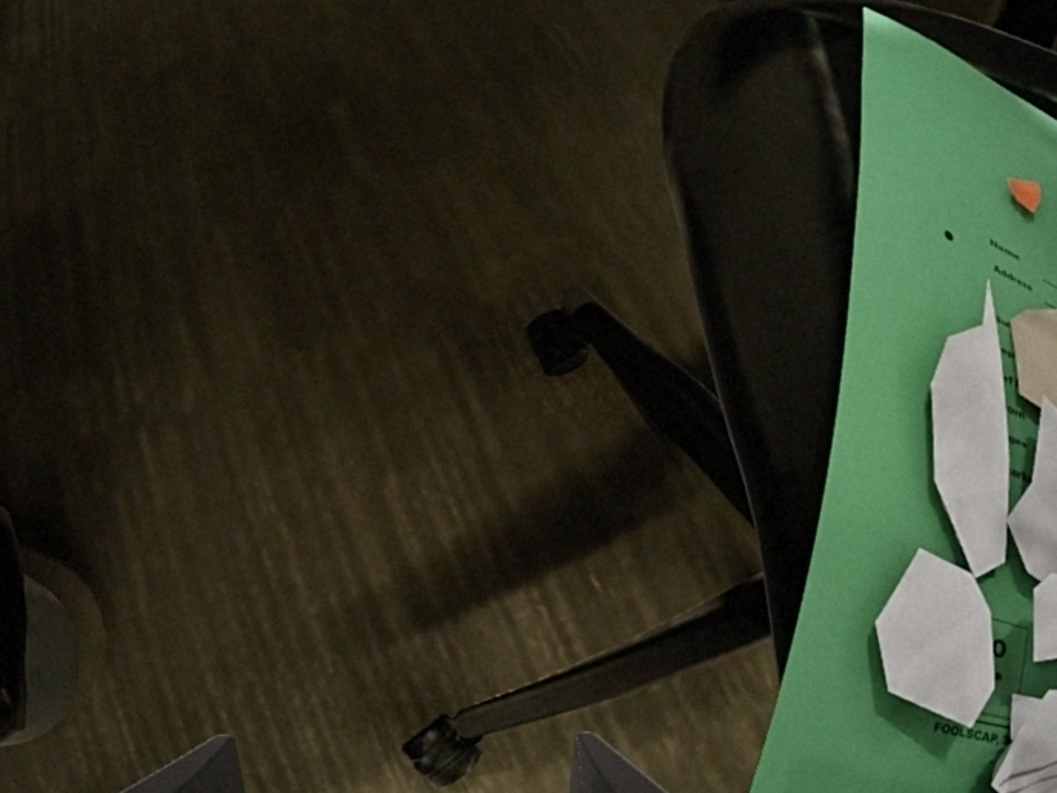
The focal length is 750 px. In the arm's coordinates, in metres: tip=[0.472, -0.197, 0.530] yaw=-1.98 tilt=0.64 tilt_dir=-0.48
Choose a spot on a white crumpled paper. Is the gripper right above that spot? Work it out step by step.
White crumpled paper: at (1053, 736)
Going straight down, the gripper lands at: (409, 702)
Error right in the picture ≈ 0.189 m
Error up in the picture ≈ -0.025 m
Picture right, in the arm's axes = (cos(yaw), sin(yaw)) = (cos(-1.98), sin(-1.98)) = (-0.398, -0.917)
Picture up, in the arm's axes = (-sin(yaw), cos(yaw)) = (0.917, -0.398)
Move = error right × picture right + error up × picture up = 0.189 × (-0.398, -0.917) + (-0.025) × (0.917, -0.398) = (-0.098, -0.163) m
Target = tip + move = (0.472, -0.197) + (-0.098, -0.163) = (0.374, -0.360) m
Length of the move = √((-0.098)² + (-0.163)²) = 0.190 m
Lined up (within 0.02 m)? 0.190 ≥ 0.02, so no
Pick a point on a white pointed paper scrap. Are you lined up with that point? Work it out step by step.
White pointed paper scrap: at (977, 404)
Going straight down, the gripper lands at: (409, 702)
Error right in the picture ≈ 0.188 m
Error up in the picture ≈ 0.088 m
Picture right, in the arm's axes = (cos(yaw), sin(yaw)) = (cos(-1.98), sin(-1.98)) = (-0.398, -0.917)
Picture up, in the arm's axes = (-sin(yaw), cos(yaw)) = (0.917, -0.398)
Move = error right × picture right + error up × picture up = 0.188 × (-0.398, -0.917) + 0.088 × (0.917, -0.398) = (0.006, -0.207) m
Target = tip + move = (0.472, -0.197) + (0.006, -0.207) = (0.478, -0.404) m
Length of the move = √(0.006² + (-0.207)²) = 0.207 m
Lined up (within 0.02 m)? 0.207 ≥ 0.02, so no
